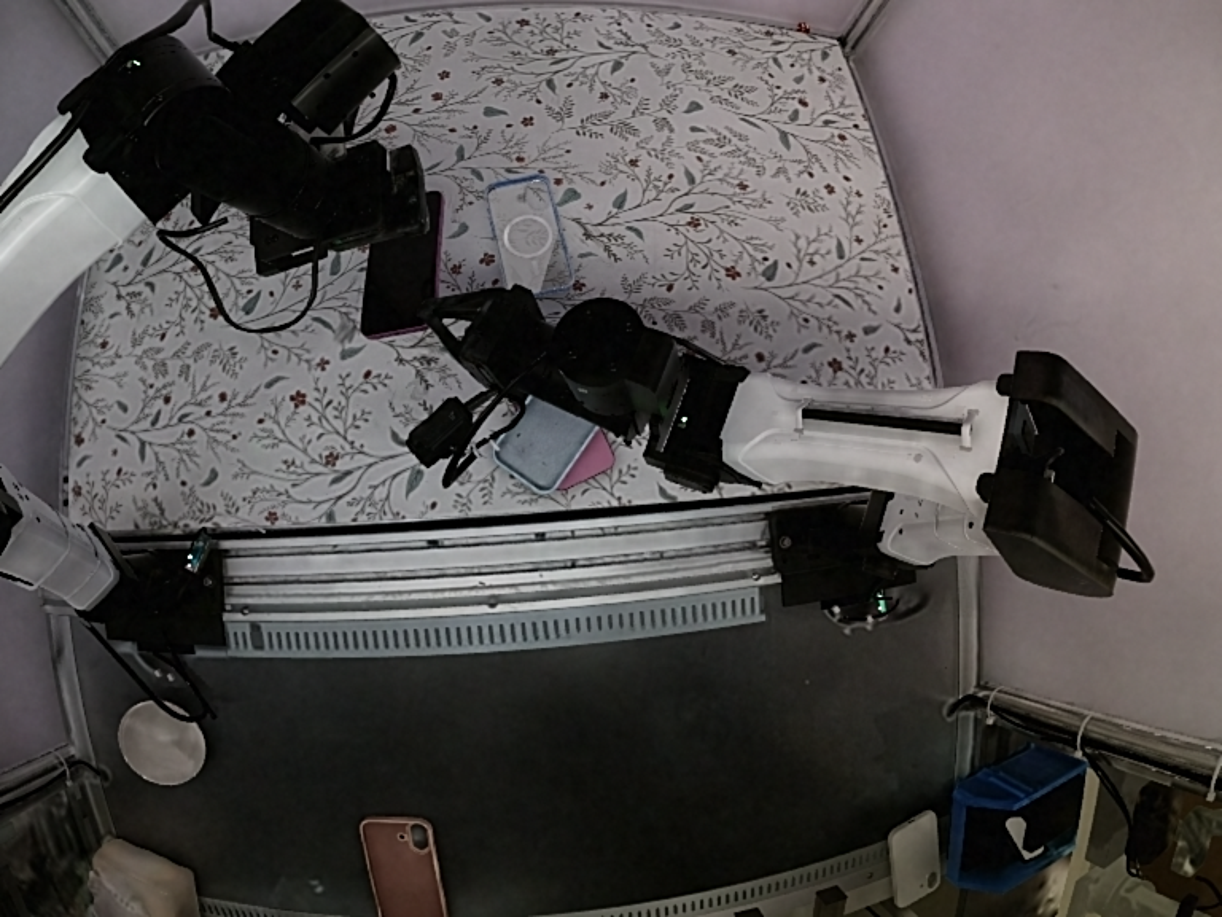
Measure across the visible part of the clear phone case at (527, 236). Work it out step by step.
Physical size: about 7.6 cm
Edges: (494, 244), (561, 229)
Apparent size = sqrt((561 - 494)^2 + (244 - 229)^2) = 69 px
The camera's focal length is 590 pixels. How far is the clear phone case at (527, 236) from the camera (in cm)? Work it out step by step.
Depth = focal length * physical size / apparent size = 590 * 7.6 / 69 = 65.0 cm
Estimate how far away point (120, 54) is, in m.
0.150
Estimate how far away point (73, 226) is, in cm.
16.1
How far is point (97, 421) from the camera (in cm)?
52.4
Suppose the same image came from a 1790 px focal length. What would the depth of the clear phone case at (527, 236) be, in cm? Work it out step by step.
Depth = focal length * physical size / apparent size = 1790 * 7.6 / 69 = 197.2 cm
